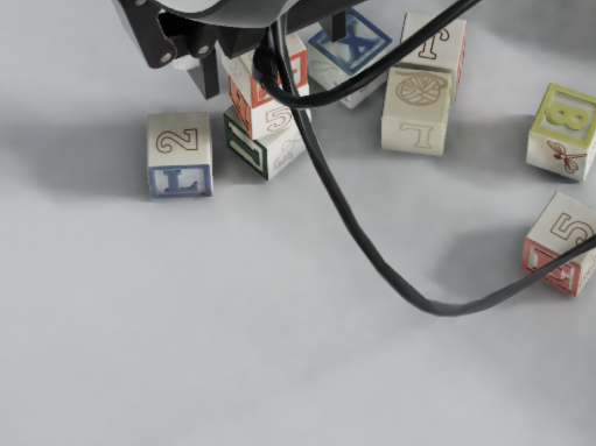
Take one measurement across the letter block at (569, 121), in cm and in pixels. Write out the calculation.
Real span ~ 4.1 cm
Opposite edges: (552, 172), (579, 92)
Span in the image = sqrt((579 - 552)**2 + (172 - 92)**2) = 84 px
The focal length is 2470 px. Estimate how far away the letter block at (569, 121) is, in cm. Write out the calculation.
Distance from the camera = focal length * real span / span in the image = 2470 * 4.1 / 84 = 120.6 cm
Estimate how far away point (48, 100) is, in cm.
122.7
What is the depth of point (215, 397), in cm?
113.8
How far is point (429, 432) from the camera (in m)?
1.126
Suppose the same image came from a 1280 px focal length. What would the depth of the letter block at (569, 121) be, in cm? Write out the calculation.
Distance from the camera = focal length * real span / span in the image = 1280 * 4.1 / 84 = 62.5 cm
